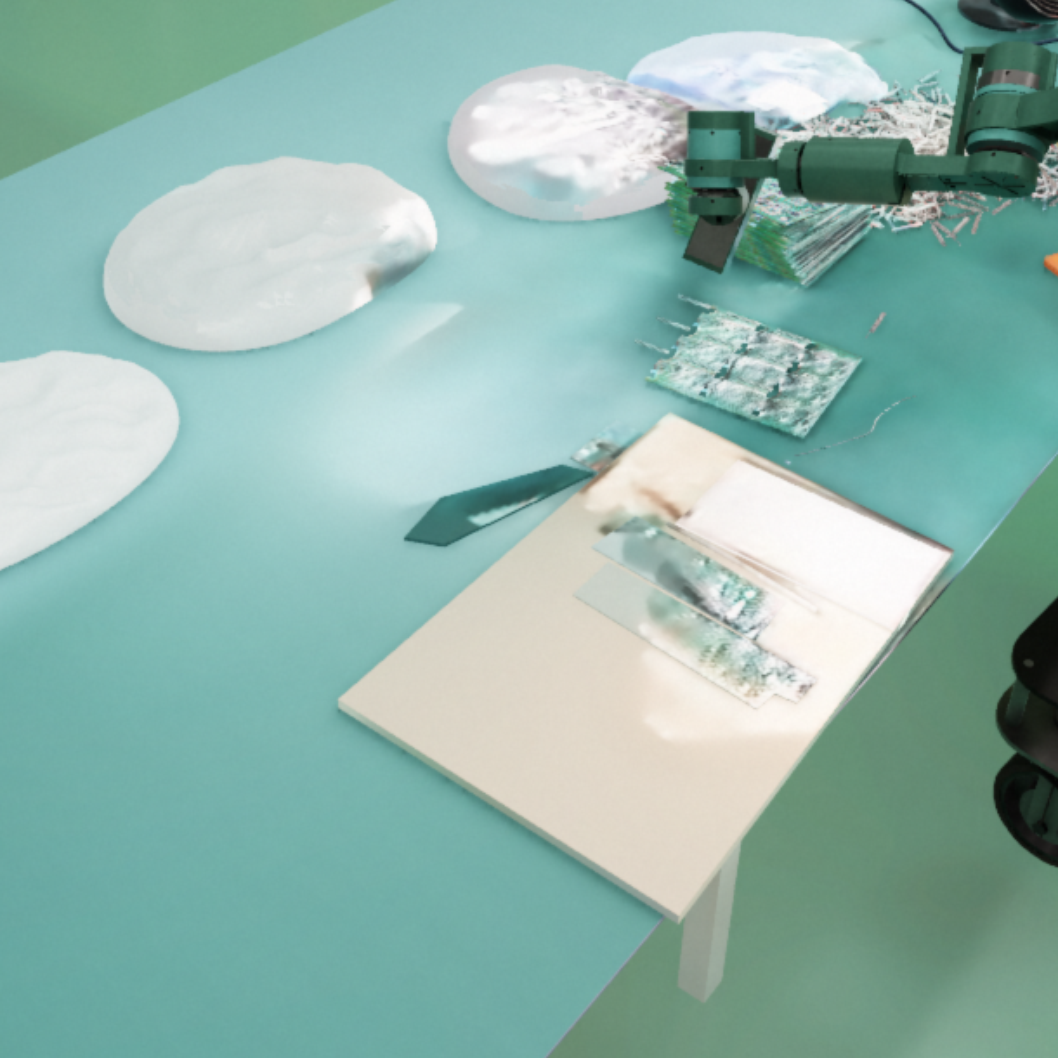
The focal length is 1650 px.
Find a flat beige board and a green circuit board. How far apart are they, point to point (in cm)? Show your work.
Flat beige board: at (467, 703), depth ≈ 134.6 cm
Green circuit board: at (720, 339), depth ≈ 176.9 cm
Offset across the image ≈ 37.8 cm
Depth offset = 176.9 − 134.6 = 42.3 cm
Distance = √(offset across the image² + depth offset²) = √(37.8² + 42.3²) = 56.7 cm
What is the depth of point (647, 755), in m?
1.318
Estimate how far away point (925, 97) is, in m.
2.265
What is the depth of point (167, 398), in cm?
160.0
